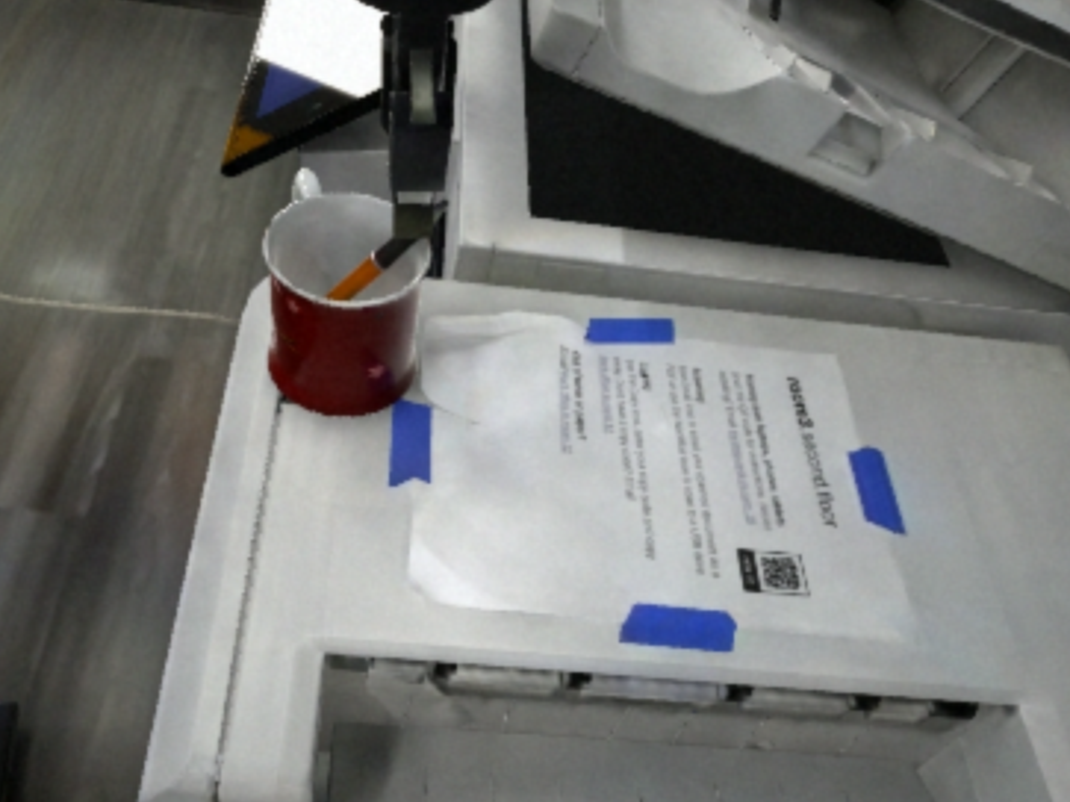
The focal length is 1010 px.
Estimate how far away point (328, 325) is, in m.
0.539
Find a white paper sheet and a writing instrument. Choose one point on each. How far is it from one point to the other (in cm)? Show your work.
White paper sheet: pixel (776, 532), depth ≈ 57.9 cm
Writing instrument: pixel (372, 269), depth ≈ 57.0 cm
Difference in the image plane ≈ 27.5 cm
Depth difference = 57.9 − 57.0 = 0.9 cm
Total distance = √(difference in the image plane² + depth difference²) = √(27.5² + 0.9²) = 27.5 cm
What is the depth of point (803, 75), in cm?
61.2
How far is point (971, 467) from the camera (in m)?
0.629
